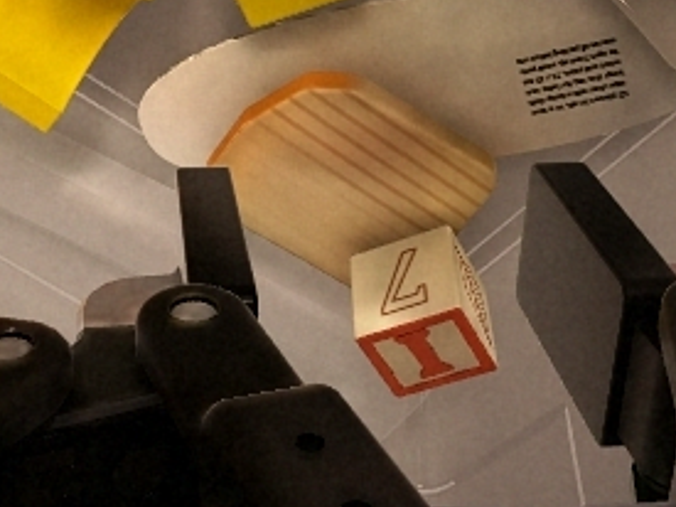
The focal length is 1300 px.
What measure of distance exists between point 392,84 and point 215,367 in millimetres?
226

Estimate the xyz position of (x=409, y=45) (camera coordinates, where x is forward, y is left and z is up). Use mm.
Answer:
(328, -18, 52)

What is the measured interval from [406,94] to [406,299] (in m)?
0.05

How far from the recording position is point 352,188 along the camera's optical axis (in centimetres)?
35.1

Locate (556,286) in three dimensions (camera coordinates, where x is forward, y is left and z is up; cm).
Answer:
(16.7, -2.8, -0.4)

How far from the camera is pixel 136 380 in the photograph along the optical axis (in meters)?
0.13

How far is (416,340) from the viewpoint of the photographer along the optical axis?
1.136ft

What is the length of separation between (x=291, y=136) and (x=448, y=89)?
4.2 centimetres

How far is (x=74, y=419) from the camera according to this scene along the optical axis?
12.1cm

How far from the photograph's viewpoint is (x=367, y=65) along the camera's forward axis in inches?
13.10

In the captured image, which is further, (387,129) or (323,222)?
(323,222)

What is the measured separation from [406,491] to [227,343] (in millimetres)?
31

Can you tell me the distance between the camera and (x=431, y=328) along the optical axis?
34.4cm

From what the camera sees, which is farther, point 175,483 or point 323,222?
point 323,222

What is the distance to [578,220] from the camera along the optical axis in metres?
0.16

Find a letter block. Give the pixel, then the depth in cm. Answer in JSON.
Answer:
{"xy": [396, 316], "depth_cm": 34.4}

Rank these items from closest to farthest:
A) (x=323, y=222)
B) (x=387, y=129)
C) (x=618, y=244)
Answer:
1. (x=618, y=244)
2. (x=387, y=129)
3. (x=323, y=222)

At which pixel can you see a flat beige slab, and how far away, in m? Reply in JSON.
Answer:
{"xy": [544, 82], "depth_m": 0.333}

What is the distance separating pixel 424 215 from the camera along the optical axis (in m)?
0.36
